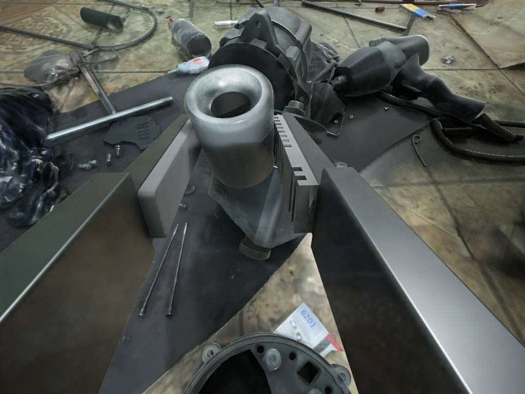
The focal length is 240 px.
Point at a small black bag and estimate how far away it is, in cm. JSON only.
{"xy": [55, 170], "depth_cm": 31.5}
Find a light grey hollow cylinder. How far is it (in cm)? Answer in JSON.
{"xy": [245, 101], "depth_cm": 8.2}
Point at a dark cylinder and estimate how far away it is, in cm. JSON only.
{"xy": [91, 18], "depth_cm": 55.1}
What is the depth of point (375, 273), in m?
0.03
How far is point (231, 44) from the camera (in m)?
0.30
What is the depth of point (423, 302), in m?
0.02
